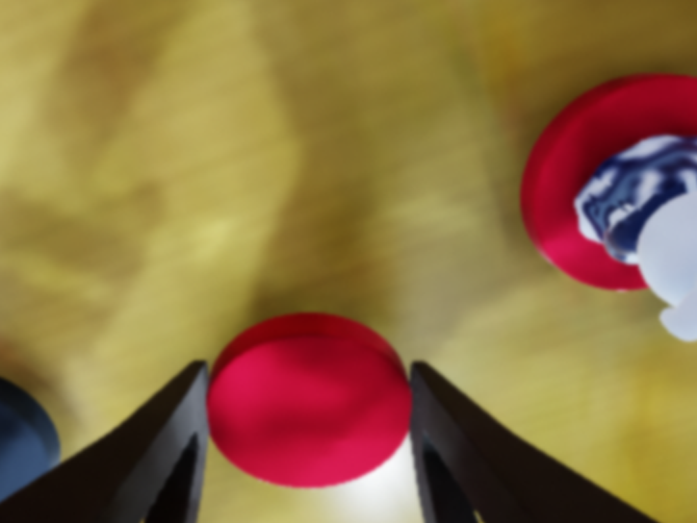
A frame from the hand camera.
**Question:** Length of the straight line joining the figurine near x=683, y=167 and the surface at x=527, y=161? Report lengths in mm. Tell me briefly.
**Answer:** Around 27 mm.

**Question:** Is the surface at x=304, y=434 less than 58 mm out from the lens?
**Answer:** Nope

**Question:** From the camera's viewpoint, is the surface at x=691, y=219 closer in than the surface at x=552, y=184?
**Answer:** Yep

